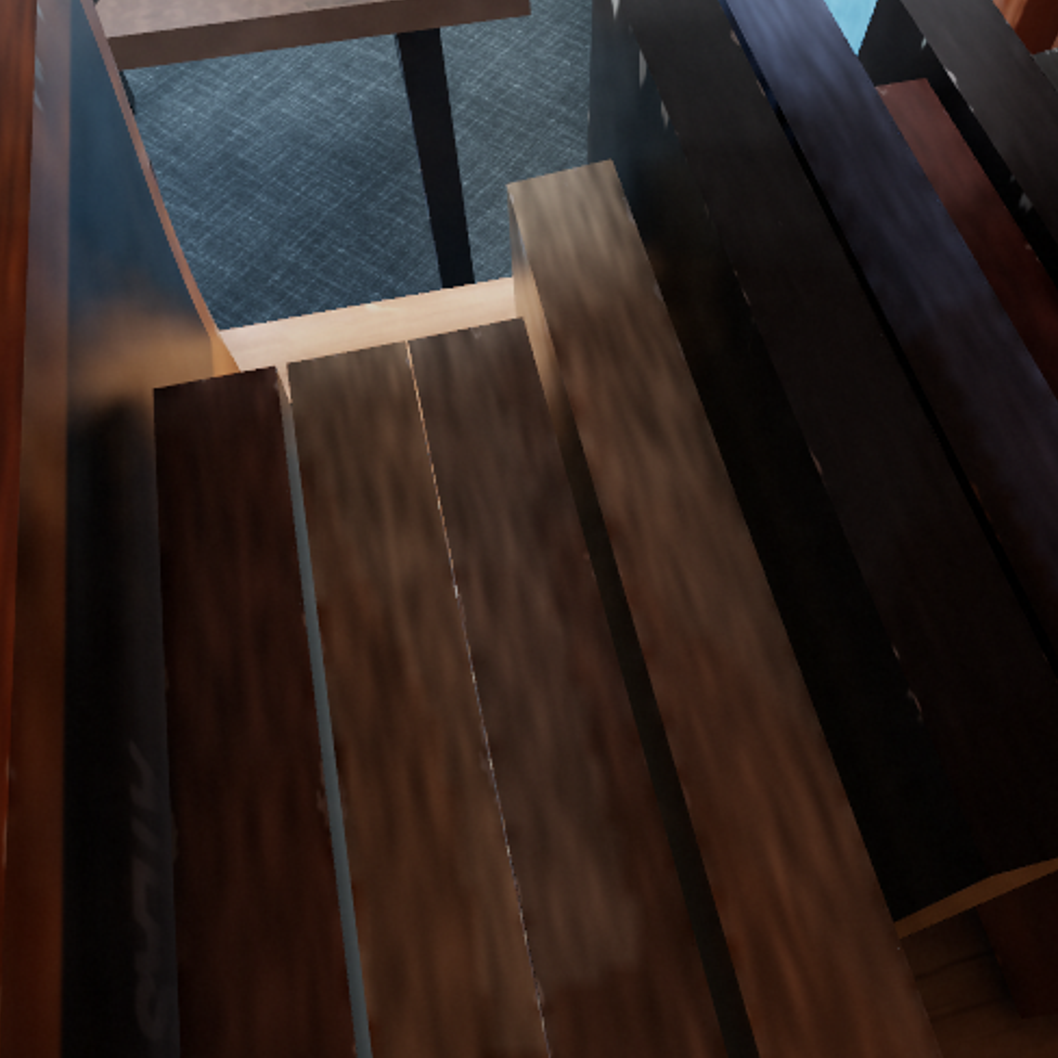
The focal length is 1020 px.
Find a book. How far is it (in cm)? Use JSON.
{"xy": [519, 534], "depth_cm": 18.7}
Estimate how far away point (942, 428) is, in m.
0.174
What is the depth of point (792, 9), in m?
0.227
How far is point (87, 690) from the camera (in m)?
0.138
